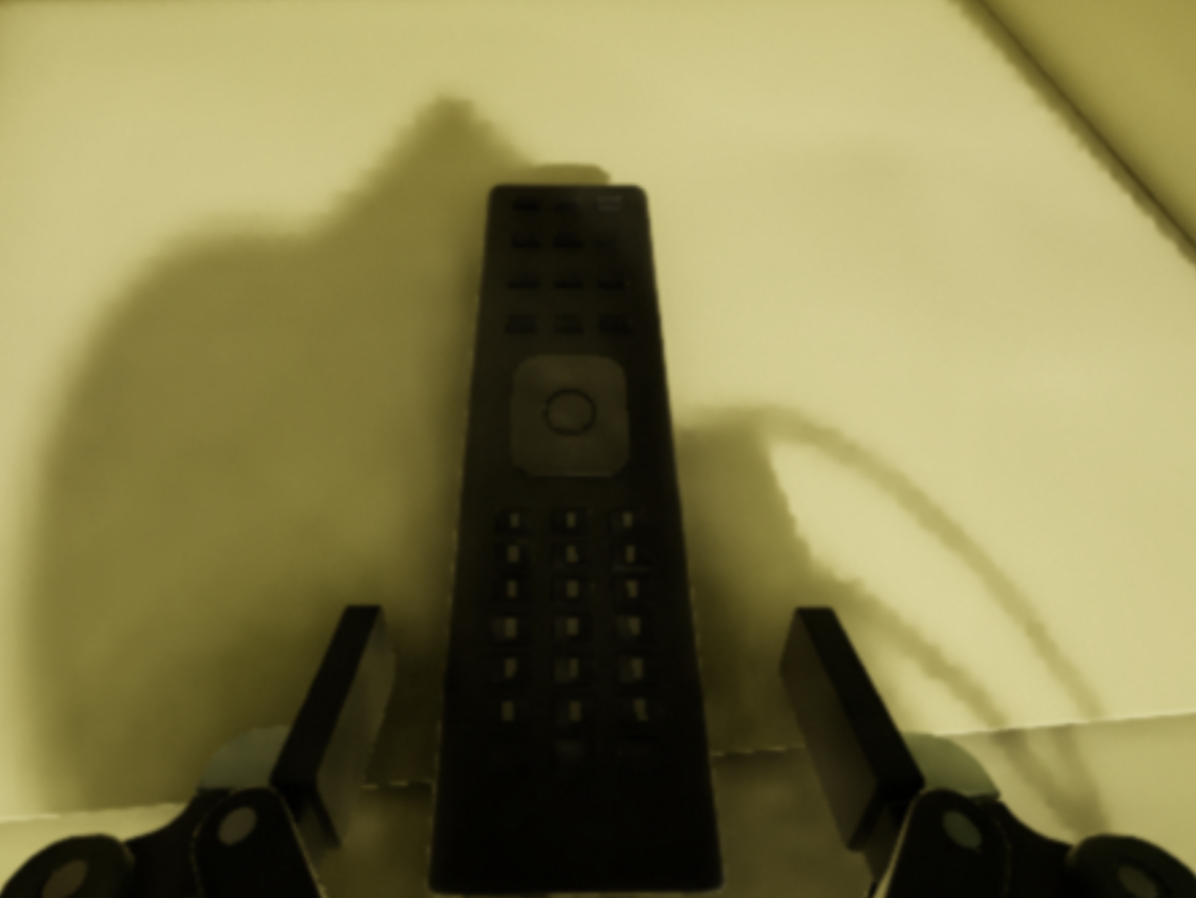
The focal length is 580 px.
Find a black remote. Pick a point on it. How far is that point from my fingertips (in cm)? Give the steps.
Where the fingertips would meet: pixel (587, 592), depth ≈ 13.5 cm
Black remote: pixel (554, 662), depth ≈ 11.4 cm
Ahead = object depth − fingertip depth = 11.4 − 13.5 = -2.1 cm
Right of the fingertips ≈ -0.7 cm
Down from the fingertips ≈ 0.9 cm
Distance = √(ahead² + right² + down²) = √((-2.1)² + (-0.7)² + 0.9²) = 2.4 cm
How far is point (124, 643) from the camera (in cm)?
13.9
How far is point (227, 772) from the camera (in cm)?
9.0
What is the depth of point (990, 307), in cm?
19.6
